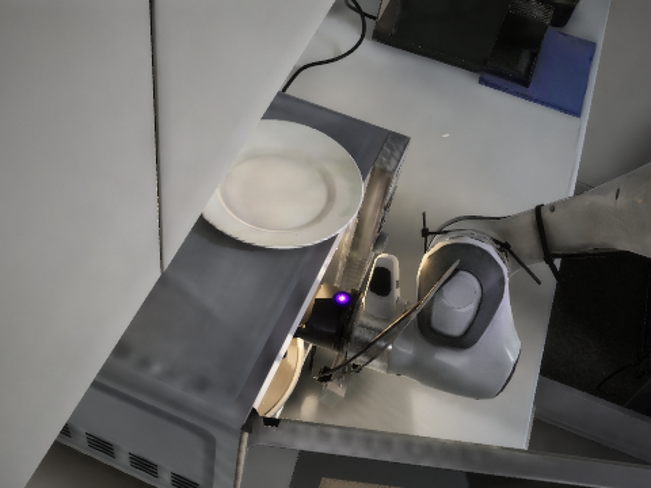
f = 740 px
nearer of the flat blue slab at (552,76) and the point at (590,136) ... The flat blue slab at (552,76).
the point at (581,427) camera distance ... 3.9 feet.
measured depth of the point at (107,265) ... 0.7 feet.
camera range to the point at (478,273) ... 2.5 feet.
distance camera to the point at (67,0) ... 0.4 feet.
